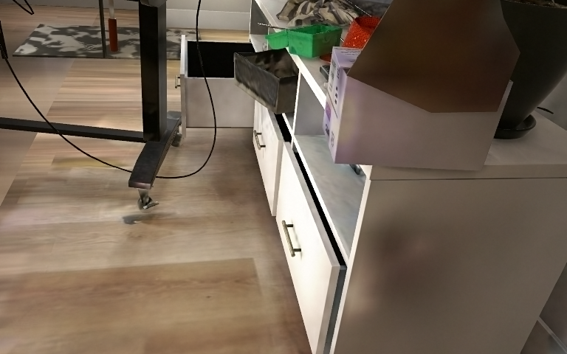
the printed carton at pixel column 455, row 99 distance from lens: 0.67 meters.
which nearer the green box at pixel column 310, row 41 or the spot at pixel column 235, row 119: The green box at pixel column 310, row 41.
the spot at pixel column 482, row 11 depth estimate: 0.61 meters.
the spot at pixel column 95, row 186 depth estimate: 1.68 meters.
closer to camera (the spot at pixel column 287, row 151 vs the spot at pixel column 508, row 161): The spot at pixel column 508, row 161.
